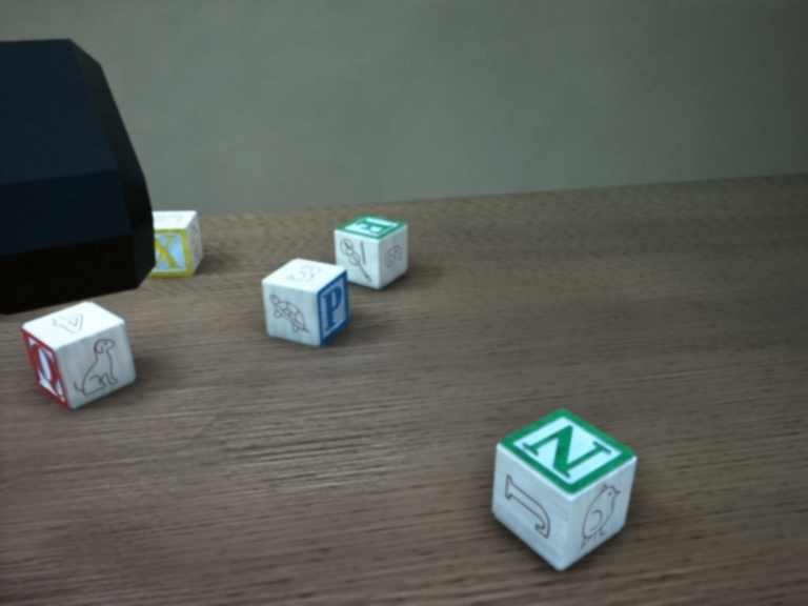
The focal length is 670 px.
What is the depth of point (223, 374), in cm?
29.5
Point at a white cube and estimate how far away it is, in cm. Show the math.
Pixel: (83, 362)
Edges: (33, 372), (128, 338)
Span in pixels = √((128 − 33)² + (372 − 338)²) = 101 px
True span ≈ 4.2 cm
Depth = focal length × true span / span in pixels = 670 × 4.2 / 101 = 27.9 cm
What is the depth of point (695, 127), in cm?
54.1
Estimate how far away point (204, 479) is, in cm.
23.4
